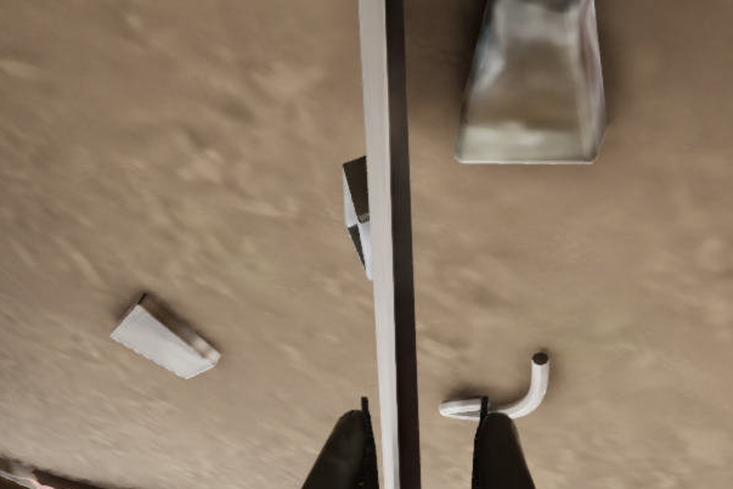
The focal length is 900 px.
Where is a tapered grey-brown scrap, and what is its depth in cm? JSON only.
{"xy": [536, 108], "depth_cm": 22.6}
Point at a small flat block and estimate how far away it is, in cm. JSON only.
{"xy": [150, 331], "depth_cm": 42.8}
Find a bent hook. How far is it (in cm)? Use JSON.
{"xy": [539, 369], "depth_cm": 34.4}
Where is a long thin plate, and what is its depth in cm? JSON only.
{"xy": [384, 224], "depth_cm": 14.7}
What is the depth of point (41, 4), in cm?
27.5
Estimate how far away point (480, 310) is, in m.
0.337
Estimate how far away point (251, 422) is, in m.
0.504
